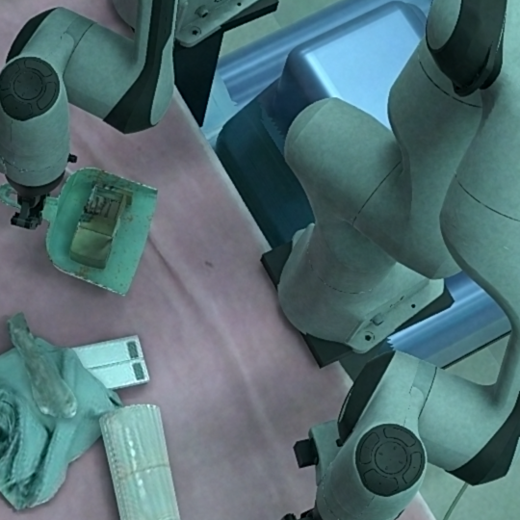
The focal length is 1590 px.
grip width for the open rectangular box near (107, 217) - 0.05m
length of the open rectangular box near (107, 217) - 0.11m
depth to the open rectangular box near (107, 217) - 2.06m
